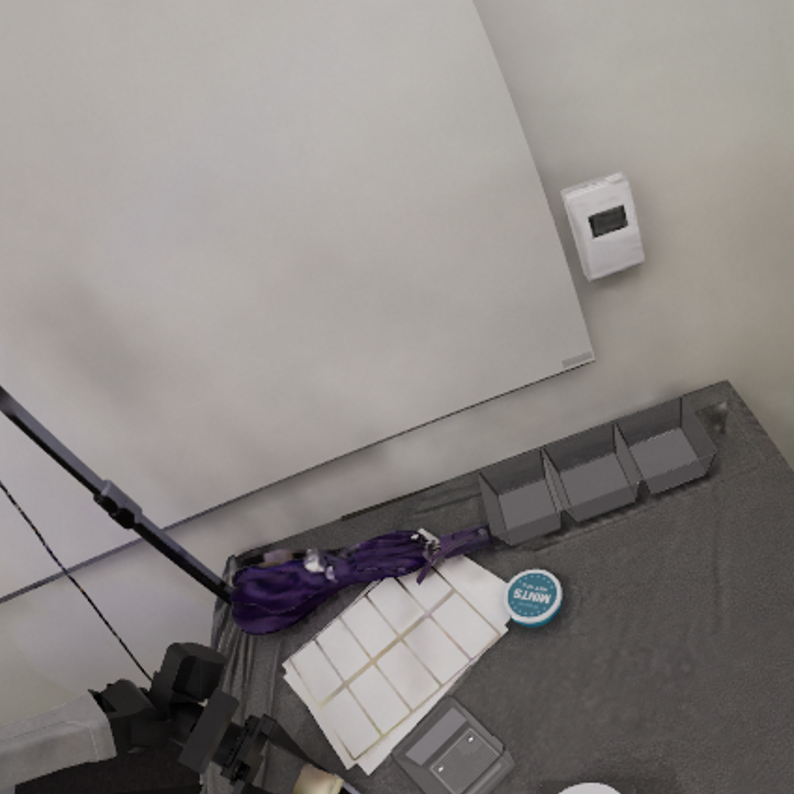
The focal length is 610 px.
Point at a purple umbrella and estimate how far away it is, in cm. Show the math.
Position in the image: (271, 580)
Endpoints: (231, 601), (493, 541)
Apparent size = √((493 - 231)² + (601 - 541)²) = 269 px
Physical size ≈ 39.7 cm
Depth = focal length · physical size / apparent size = 610 · 39.7 / 269 = 90.0 cm
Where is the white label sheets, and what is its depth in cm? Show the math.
Position in the image: (348, 682)
Endpoints: (319, 725), (478, 566)
Apparent size = √((478 - 319)² + (725 - 566)²) = 225 px
Physical size ≈ 31.4 cm
Depth = focal length · physical size / apparent size = 610 · 31.4 / 225 = 85.1 cm
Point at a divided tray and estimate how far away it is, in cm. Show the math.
Position in the image: (574, 464)
Endpoints: (486, 512), (703, 431)
Apparent size = √((703 - 486)² + (512 - 431)²) = 232 px
Physical size ≈ 33.3 cm
Depth = focal length · physical size / apparent size = 610 · 33.3 / 232 = 87.6 cm
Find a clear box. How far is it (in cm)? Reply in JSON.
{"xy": [467, 776], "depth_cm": 65.8}
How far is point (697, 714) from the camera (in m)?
0.608
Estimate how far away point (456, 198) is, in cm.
65.5
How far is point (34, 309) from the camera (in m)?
0.662
